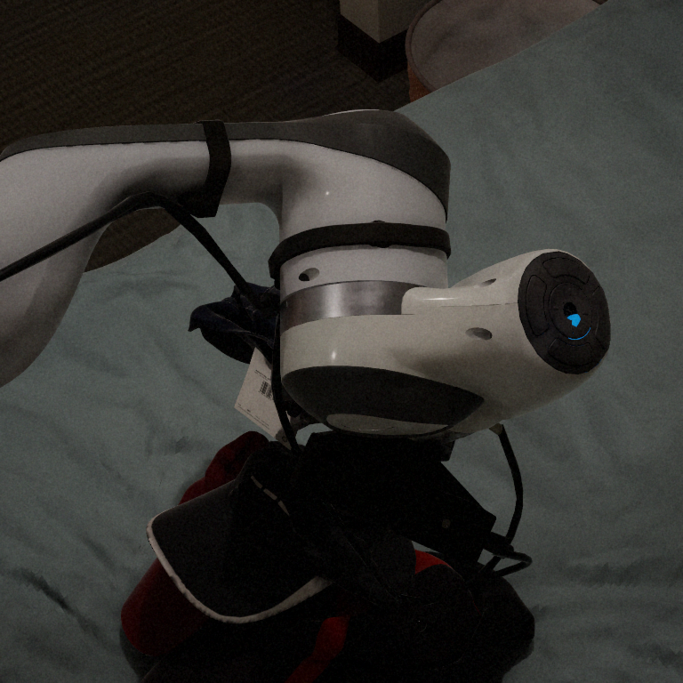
which is deeper the surface at (665, 112) or the surface at (63, 274)
The surface at (665, 112)
Work out how far the surface at (83, 611) is from the camera's viewpoint.
1.33 m
Range to the surface at (582, 658)?
1.31 m
What's the as-the-crow-flies distance from the surface at (15, 618) to the surface at (63, 274)?
0.65 m
Find the depth of the surface at (439, 13).
2.55 m
What's the distance from my viewpoint to the surface at (421, 39)?
2.53 m
Measure how far the surface at (582, 658) and the surface at (665, 112) are from each other.
0.74 m
